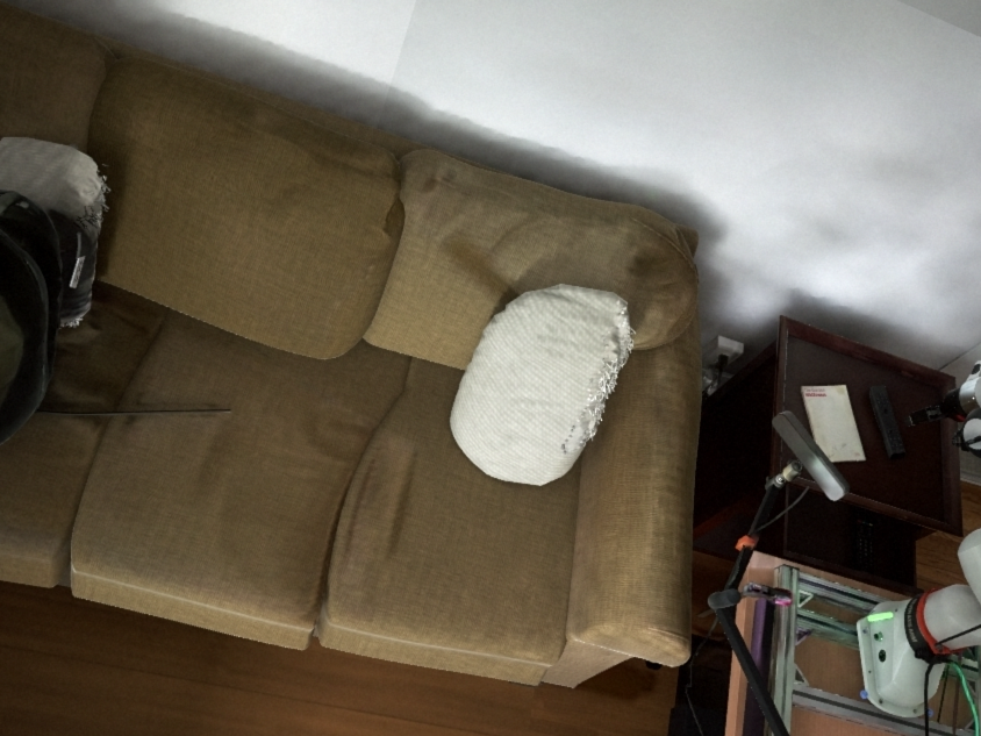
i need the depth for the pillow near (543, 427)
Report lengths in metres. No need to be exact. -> 2.1
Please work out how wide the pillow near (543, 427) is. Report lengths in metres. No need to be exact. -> 0.3
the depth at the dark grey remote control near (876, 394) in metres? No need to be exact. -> 2.4
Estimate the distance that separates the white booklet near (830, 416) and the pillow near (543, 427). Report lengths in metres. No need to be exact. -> 0.7
